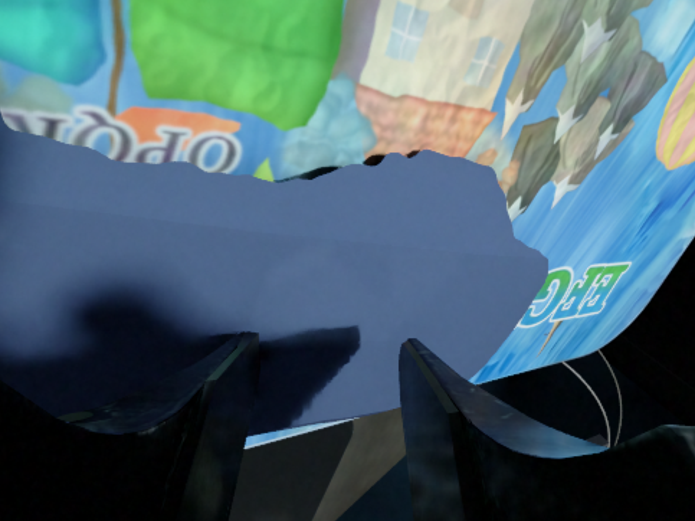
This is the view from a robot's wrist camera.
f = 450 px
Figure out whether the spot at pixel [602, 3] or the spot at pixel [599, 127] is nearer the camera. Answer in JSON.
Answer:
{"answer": "spot at pixel [602, 3]"}
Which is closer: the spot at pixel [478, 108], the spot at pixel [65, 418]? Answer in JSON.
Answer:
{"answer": "spot at pixel [65, 418]"}
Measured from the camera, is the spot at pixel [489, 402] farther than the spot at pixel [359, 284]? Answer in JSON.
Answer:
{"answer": false}
